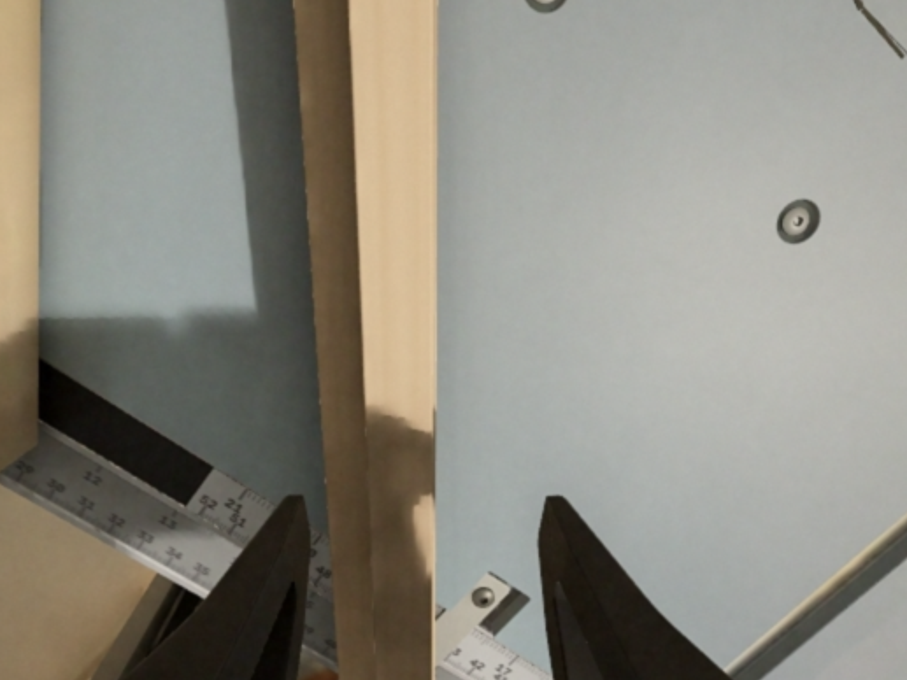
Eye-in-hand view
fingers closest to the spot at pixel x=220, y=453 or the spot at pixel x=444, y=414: spot at pixel x=444, y=414
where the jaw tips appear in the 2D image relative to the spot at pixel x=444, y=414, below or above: below
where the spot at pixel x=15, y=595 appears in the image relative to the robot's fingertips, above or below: below
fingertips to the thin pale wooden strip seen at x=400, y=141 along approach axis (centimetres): 2.5
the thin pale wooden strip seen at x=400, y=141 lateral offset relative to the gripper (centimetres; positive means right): -0.4
